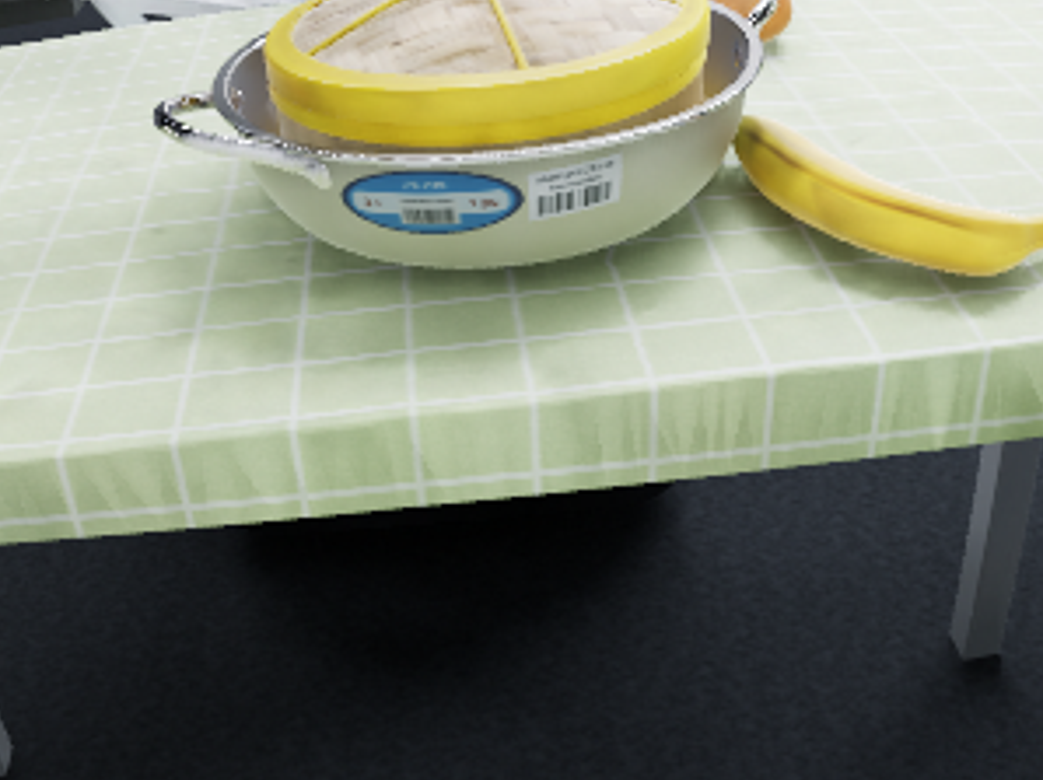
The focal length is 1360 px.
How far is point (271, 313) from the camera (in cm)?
61.4
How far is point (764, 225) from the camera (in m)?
0.639
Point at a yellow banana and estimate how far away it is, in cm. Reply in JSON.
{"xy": [771, 141], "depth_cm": 63.3}
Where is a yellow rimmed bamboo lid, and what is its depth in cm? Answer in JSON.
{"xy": [512, 68], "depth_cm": 58.3}
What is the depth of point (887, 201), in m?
0.570
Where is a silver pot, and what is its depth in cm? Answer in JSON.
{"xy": [614, 201], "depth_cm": 58.8}
